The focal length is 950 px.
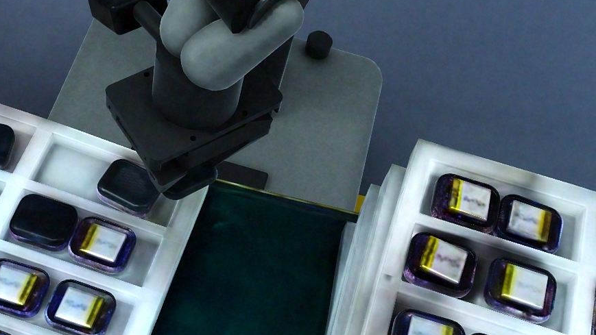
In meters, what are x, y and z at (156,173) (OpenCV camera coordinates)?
(-0.092, 0.004, 0.617)

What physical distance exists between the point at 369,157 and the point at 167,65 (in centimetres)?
109.8

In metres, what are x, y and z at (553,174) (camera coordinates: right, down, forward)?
(0.458, 0.012, 1.698)

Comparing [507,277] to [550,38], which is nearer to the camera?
[507,277]

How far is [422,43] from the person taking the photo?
1.813 m

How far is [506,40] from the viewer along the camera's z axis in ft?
6.082

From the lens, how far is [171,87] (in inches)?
22.67

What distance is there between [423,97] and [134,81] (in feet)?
3.865

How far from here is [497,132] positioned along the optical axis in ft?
5.668

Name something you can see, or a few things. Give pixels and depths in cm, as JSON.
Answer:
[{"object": "black cover", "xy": [47, 220], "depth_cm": 72.4}, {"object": "open casing", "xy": [18, 295], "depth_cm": 69.0}]

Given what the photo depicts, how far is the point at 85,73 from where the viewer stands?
1409mm

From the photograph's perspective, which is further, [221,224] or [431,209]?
[221,224]

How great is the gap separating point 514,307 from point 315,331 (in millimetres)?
174

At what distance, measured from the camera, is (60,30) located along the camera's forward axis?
1.686 metres

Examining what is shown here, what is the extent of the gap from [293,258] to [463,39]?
3.800ft

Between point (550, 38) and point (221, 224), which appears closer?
point (221, 224)

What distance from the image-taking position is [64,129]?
2.542 feet

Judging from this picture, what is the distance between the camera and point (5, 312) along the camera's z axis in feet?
2.264
